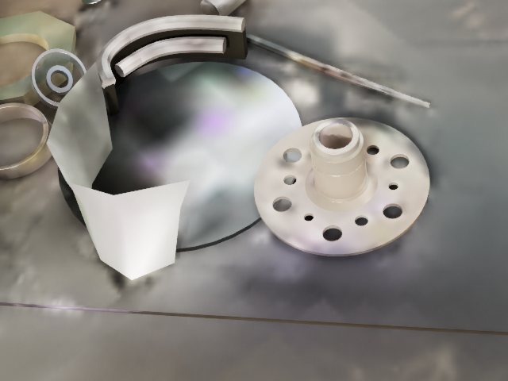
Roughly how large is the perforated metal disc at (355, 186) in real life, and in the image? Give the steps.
Actual span: about 10.1 cm
Edges: (254, 186), (429, 186)
Apparent span = 429 - 254 = 175 px
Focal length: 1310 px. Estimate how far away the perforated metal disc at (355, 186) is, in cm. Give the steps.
Depth = focal length * actual span / apparent span = 1310 * 10.1 / 175 = 75.6 cm
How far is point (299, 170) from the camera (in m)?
0.759
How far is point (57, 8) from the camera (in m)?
0.887
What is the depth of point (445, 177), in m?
0.750
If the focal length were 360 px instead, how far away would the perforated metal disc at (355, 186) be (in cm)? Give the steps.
Depth = focal length * actual span / apparent span = 360 * 10.1 / 175 = 20.8 cm
